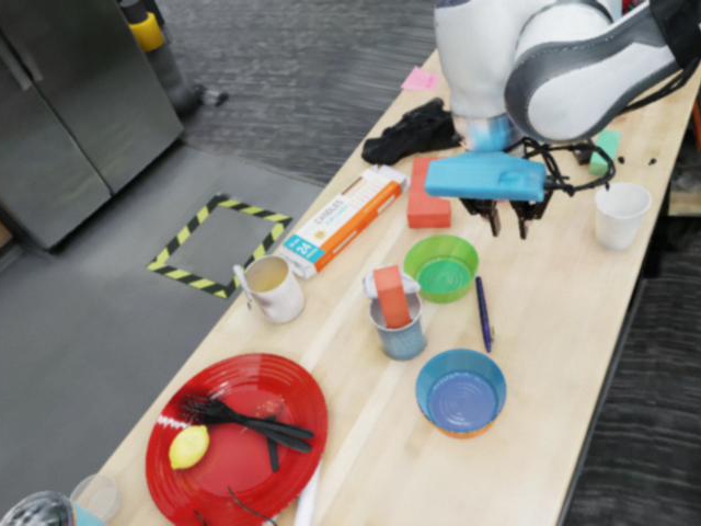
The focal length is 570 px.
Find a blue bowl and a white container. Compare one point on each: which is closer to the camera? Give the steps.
Blue bowl: at (469, 398), depth ≈ 78.1 cm
White container: at (257, 279), depth ≈ 92.7 cm
Comparison: 78.1 < 92.7
Closer to the camera: blue bowl
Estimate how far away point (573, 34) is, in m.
0.496
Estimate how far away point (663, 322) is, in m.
1.912
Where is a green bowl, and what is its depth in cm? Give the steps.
Pixel: (435, 259)
Edges: (404, 269), (477, 269)
Apparent size = 477 - 404 = 73 px
Physical size ≈ 11.8 cm
Distance from the camera = focal length × physical size / apparent size = 570 × 11.8 / 73 = 92.1 cm
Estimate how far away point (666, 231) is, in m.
2.101
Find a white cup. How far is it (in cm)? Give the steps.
Pixel: (611, 219)
Edges: (623, 183), (623, 249)
Apparent size = 249 - 183 = 66 px
Physical size ≈ 10.6 cm
Distance from the camera = focal length × physical size / apparent size = 570 × 10.6 / 66 = 91.5 cm
